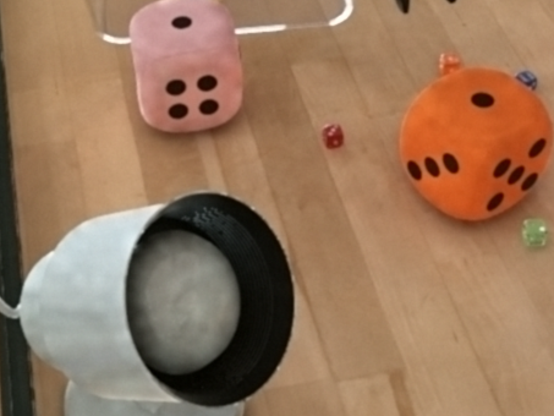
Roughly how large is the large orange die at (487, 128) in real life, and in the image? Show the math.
Actual size ~ 10.5 cm
Opposite edges: (422, 194), (528, 88)
Size in the image = sqrt((528 - 422)**2 + (194 - 88)**2) = 150 px
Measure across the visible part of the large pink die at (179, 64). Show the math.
Actual size ~ 8.2 cm
Opposite edges: (134, 71), (240, 56)
Size in the image = sqrt((240 - 134)**2 + (71 - 56)**2) = 107 px
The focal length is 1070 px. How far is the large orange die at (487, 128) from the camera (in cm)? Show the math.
Depth = focal length * actual size / size in the image = 1070 * 10.5 / 150 = 74.9 cm
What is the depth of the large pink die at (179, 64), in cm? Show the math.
Depth = focal length * actual size / size in the image = 1070 * 8.2 / 107 = 82.0 cm
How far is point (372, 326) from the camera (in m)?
0.720
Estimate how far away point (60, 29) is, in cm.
96.3
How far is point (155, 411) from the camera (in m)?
0.665
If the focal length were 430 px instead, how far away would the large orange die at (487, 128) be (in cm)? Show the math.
Depth = focal length * actual size / size in the image = 430 * 10.5 / 150 = 30.1 cm
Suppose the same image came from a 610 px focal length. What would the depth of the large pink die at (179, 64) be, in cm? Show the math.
Depth = focal length * actual size / size in the image = 610 * 8.2 / 107 = 46.7 cm
